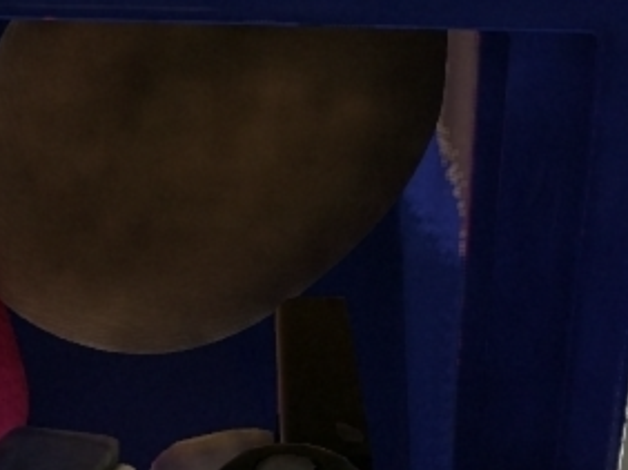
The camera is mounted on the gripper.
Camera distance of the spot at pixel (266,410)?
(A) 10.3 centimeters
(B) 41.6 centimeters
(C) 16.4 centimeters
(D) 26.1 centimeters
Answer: D
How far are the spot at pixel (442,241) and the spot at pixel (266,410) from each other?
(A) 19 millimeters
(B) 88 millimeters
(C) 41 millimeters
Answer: B
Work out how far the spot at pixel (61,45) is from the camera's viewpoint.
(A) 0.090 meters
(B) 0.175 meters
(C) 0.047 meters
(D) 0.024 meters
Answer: B
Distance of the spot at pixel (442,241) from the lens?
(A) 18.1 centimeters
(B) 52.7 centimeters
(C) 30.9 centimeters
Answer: A
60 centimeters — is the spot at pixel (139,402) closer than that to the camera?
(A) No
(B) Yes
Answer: B
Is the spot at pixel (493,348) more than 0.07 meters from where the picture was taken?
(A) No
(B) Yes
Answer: B
